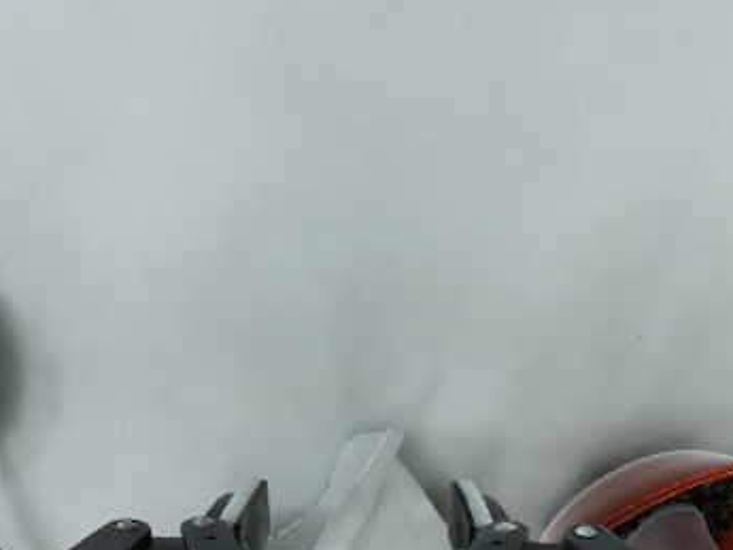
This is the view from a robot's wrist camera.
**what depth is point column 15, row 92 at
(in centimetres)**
18.5 centimetres

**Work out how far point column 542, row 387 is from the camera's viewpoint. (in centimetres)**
22.4 centimetres

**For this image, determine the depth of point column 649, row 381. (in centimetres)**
22.3 centimetres

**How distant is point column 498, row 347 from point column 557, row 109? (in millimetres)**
95 millimetres

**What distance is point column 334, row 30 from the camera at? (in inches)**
7.0 inches

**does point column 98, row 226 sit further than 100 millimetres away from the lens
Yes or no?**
Yes

